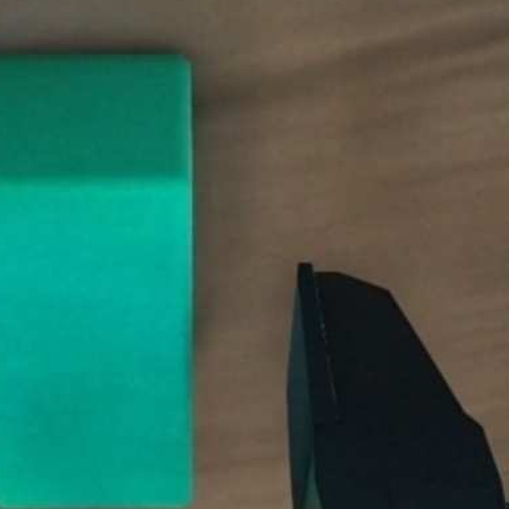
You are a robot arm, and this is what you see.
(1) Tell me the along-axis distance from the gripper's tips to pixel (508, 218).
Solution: Roughly 2.6 cm
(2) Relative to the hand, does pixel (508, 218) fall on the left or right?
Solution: Right
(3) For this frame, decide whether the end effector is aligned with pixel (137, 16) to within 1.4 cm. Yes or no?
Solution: No
